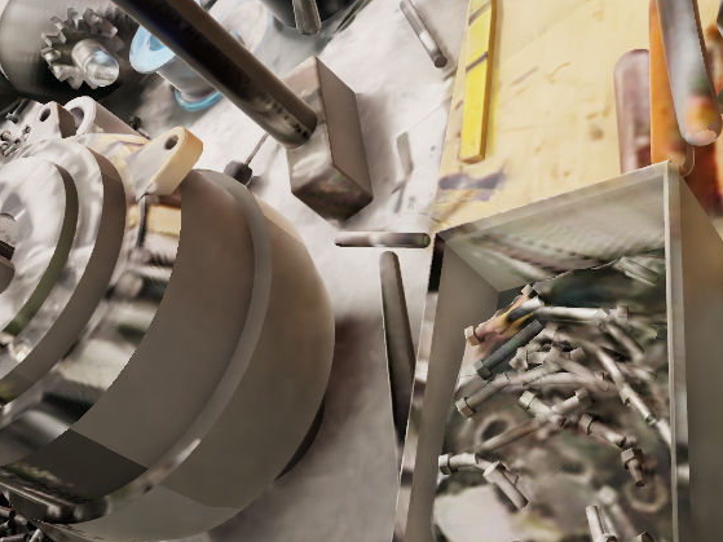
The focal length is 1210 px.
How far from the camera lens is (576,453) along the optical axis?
0.398m

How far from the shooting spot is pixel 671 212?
0.390m

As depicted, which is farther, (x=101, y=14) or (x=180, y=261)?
(x=101, y=14)

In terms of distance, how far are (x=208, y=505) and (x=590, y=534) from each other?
0.489 ft

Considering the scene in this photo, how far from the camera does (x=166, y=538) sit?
482mm

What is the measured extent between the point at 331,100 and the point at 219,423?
217 mm

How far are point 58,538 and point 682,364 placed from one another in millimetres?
303

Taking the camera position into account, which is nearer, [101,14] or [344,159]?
[344,159]

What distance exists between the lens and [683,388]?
36.1 cm

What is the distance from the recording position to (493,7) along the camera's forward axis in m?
0.588

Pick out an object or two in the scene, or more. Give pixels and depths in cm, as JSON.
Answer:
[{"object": "large grey alternator", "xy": [139, 392], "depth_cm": 42.5}, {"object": "hammer", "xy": [321, 108], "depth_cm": 59.0}]

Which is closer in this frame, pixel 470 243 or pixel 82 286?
pixel 82 286

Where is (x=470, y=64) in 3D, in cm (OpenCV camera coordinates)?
(5.2, -9.8, 57.6)

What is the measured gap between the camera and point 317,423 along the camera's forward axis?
53.6cm

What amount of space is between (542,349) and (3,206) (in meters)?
0.206

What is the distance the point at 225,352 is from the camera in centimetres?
44.3

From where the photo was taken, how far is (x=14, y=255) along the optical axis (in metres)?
0.440

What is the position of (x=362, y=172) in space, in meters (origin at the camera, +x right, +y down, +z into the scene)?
(0.001, -0.048, 0.591)
